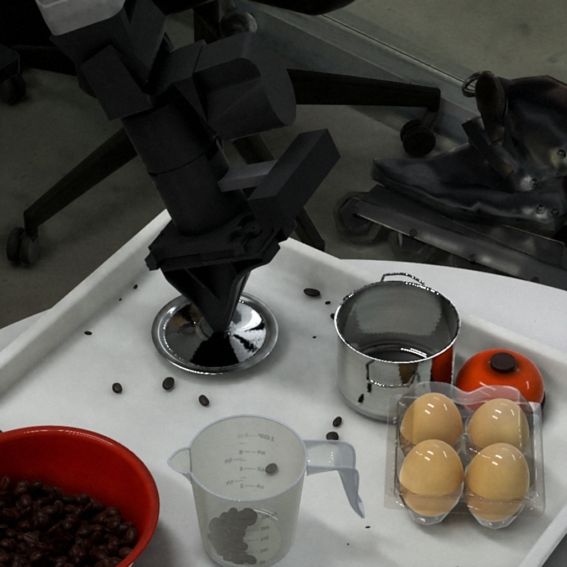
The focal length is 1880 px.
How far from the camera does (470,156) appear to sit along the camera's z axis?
8.878 ft

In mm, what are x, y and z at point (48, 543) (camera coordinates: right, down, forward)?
(-162, 179, 1295)

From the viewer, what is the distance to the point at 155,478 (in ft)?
4.514

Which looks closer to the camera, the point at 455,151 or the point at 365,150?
the point at 455,151

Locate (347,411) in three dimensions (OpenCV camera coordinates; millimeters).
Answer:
(49, 98, 1432)

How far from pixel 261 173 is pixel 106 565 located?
0.300 m

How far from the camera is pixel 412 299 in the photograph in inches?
57.26

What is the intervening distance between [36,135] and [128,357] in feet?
4.986

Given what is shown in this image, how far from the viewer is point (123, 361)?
1474 millimetres

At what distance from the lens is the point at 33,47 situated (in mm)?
2952

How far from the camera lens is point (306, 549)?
4.341ft

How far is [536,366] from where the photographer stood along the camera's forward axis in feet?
4.757

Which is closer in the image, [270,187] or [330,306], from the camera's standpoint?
[270,187]

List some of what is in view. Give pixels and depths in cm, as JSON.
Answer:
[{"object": "steel pot", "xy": [375, 339], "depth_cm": 148.1}, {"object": "clear jug", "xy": [262, 507], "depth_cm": 125.1}, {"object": "egg carton", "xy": [484, 443], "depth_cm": 130.4}]

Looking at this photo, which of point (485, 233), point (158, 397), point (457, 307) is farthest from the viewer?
point (485, 233)

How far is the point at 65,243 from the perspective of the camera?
274.1 cm

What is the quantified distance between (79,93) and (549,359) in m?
1.720

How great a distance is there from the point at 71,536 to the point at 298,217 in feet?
4.406
